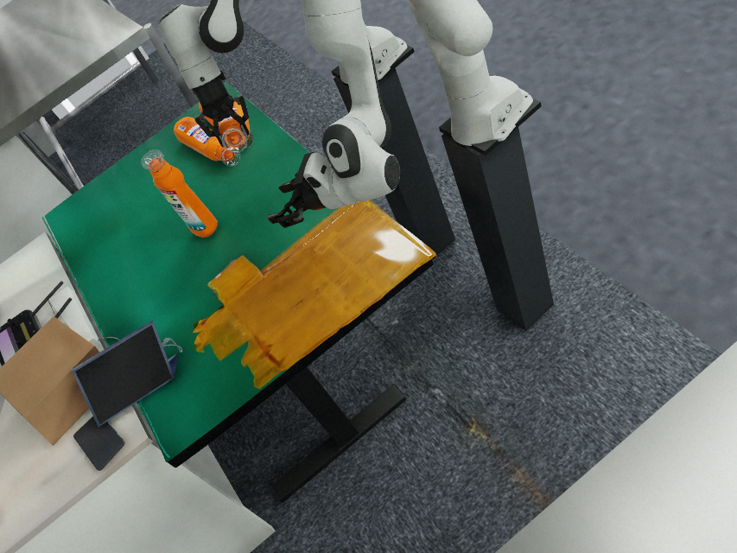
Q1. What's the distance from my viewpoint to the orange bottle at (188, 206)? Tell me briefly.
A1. 189 centimetres.

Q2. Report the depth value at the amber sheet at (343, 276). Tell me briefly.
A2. Roughly 173 centimetres.

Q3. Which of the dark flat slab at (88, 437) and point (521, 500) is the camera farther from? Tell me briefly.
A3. Point (521, 500), it's more distant.

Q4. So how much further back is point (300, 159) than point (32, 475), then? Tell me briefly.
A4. Just about 37 centimetres.

